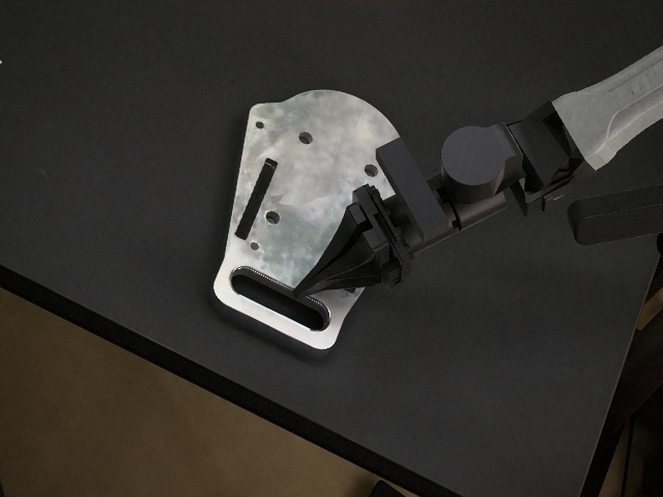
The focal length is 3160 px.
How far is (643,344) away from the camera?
3.681m

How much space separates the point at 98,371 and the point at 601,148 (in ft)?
3.277

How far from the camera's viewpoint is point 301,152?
9.803 feet

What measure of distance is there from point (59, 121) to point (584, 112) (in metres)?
0.487

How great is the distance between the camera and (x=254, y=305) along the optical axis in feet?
9.467

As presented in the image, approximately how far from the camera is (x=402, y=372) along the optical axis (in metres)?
2.931

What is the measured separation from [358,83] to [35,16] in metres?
0.326

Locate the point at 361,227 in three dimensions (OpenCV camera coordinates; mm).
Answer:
(26, -19, 2836)

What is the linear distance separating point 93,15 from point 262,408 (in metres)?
0.422

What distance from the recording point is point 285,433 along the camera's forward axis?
3.728 meters

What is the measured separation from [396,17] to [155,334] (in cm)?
47.0

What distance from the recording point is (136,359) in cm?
370.6

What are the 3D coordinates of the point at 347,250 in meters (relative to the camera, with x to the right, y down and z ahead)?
(0.015, 0.001, 2.869)

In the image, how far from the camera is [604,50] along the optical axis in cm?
320.7

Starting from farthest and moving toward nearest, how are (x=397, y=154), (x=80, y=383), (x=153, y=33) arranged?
1. (x=80, y=383)
2. (x=153, y=33)
3. (x=397, y=154)

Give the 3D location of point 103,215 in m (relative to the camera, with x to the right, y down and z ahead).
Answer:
(-0.210, -0.030, 2.900)

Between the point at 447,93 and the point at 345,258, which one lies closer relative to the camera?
the point at 345,258

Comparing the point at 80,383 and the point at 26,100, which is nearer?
the point at 26,100

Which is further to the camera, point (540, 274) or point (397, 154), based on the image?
point (540, 274)

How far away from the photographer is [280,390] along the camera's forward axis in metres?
2.875

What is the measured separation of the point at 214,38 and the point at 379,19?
18.1cm

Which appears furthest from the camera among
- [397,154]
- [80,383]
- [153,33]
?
[80,383]

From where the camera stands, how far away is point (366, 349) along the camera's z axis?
2.929m
